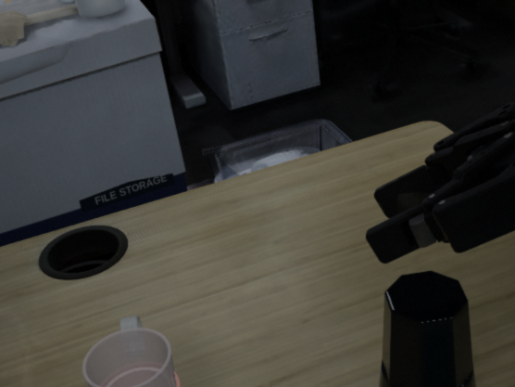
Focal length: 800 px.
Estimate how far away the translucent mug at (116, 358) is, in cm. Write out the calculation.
Physical span ≈ 6.3 cm
Opposite edges: (84, 358), (172, 358)
Apparent span = 172 - 84 = 88 px
Distance from the camera = focal length · physical span / apparent span = 800 · 6.3 / 88 = 57.3 cm
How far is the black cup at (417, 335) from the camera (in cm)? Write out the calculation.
Physical span ≈ 5.9 cm
Opposite edges: (382, 335), (470, 335)
Apparent span = 470 - 382 = 88 px
Distance from the camera = focal length · physical span / apparent span = 800 · 5.9 / 88 = 53.6 cm
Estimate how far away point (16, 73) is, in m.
1.03
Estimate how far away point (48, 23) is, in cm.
112.5
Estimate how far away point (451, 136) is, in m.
0.53
